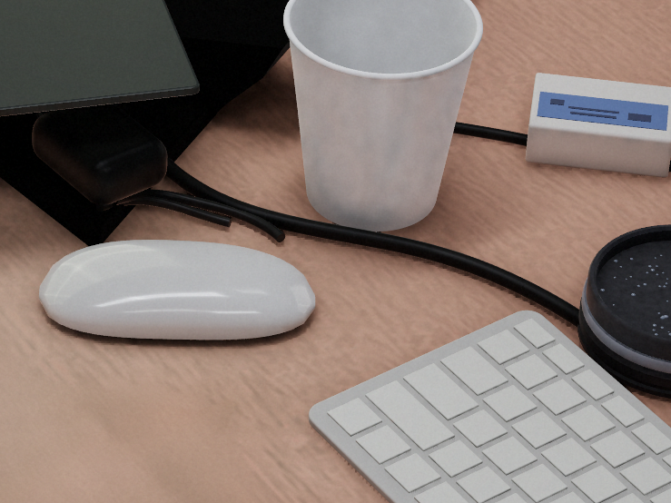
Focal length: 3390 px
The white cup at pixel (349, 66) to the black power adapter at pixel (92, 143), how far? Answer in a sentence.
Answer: I'd say 12 centimetres.
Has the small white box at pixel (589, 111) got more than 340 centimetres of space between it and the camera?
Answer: no
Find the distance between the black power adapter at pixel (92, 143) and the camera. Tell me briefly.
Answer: Depth: 141 centimetres.
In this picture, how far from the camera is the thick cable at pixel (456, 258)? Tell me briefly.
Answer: 140 centimetres or so.
